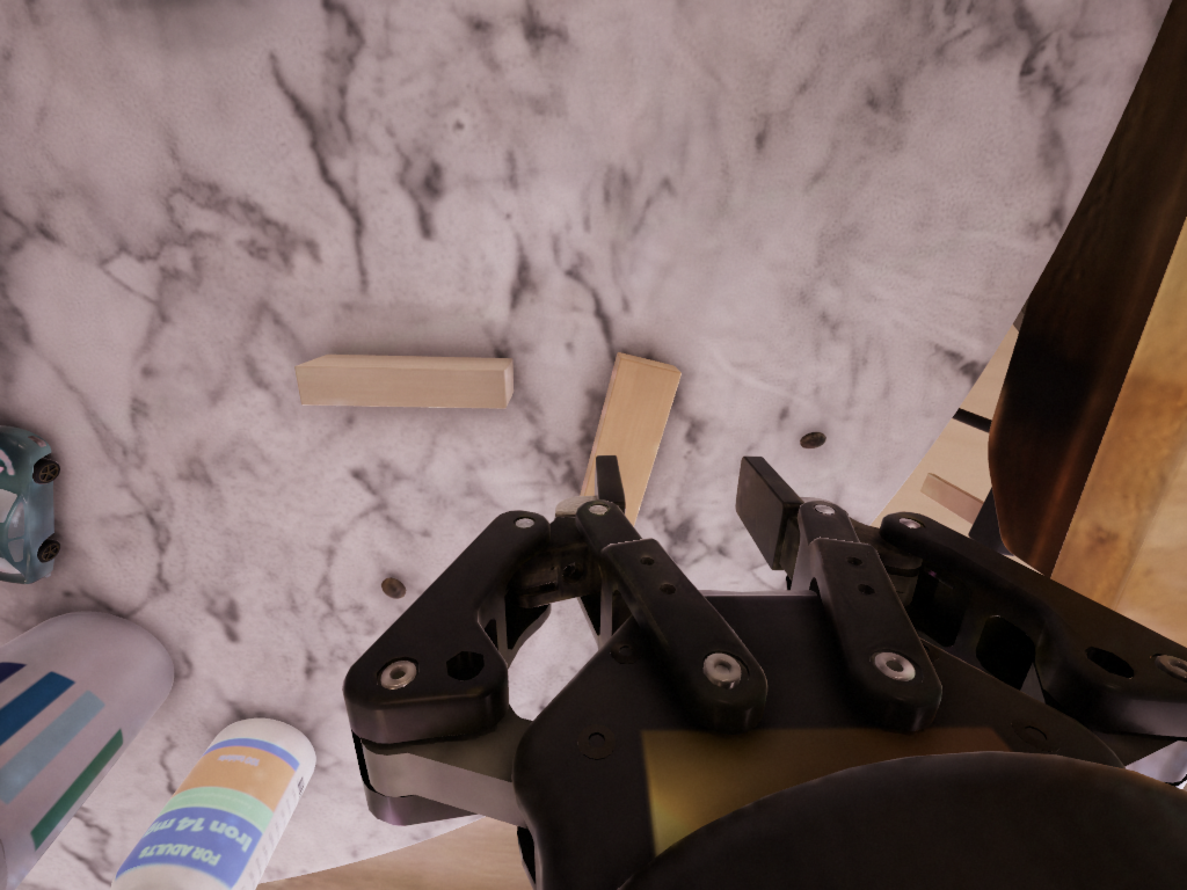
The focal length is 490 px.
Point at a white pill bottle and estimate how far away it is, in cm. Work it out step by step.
Position in the image: (198, 834)
Edges: (177, 789), (270, 858)
Size in the image = √((270 − 177)² + (858 − 789)²) = 116 px
True size ≈ 5.4 cm
Depth = focal length × true size ÷ size in the image = 490 × 5.4 ÷ 116 = 22.8 cm
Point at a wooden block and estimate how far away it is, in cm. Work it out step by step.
Position in the image: (442, 377)
Edges: (296, 379), (513, 383)
Size in the image = √((513 − 296)² + (383 − 379)²) = 217 px
True size ≈ 7.8 cm
Depth = focal length × true size ÷ size in the image = 490 × 7.8 ÷ 217 = 17.6 cm
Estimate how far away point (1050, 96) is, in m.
0.18
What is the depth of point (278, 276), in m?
0.19
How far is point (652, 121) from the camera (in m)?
0.17
